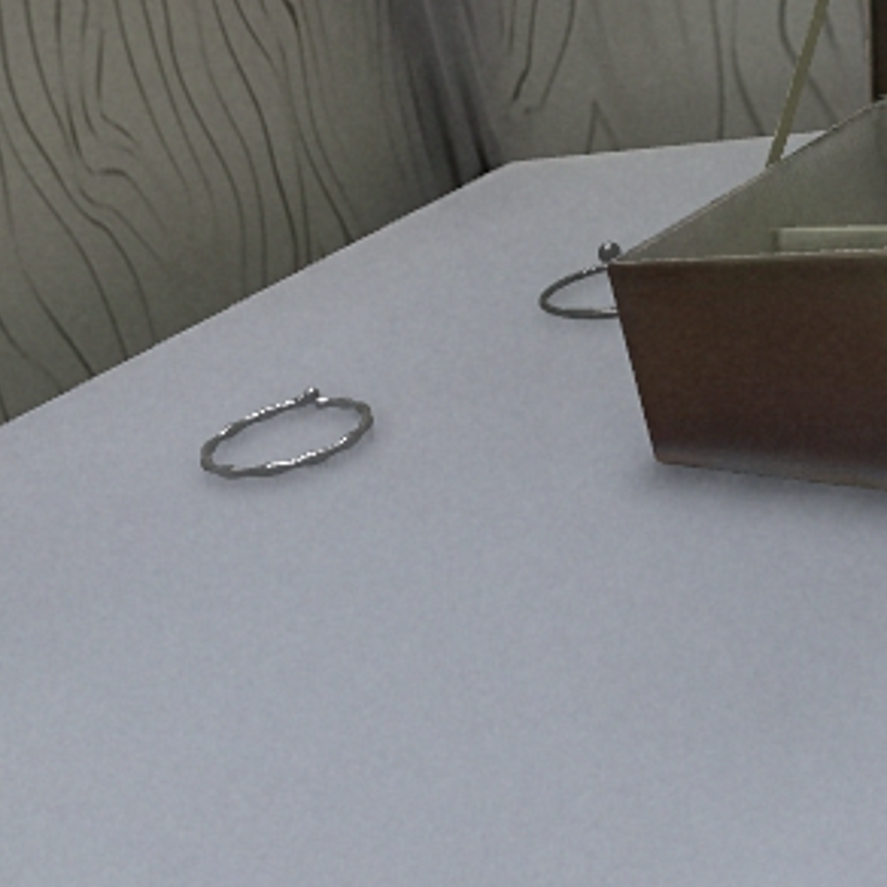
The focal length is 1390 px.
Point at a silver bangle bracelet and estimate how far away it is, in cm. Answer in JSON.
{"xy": [323, 454], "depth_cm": 48.2}
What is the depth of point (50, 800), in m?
0.326
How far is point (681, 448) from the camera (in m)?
0.396
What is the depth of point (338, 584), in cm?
39.1
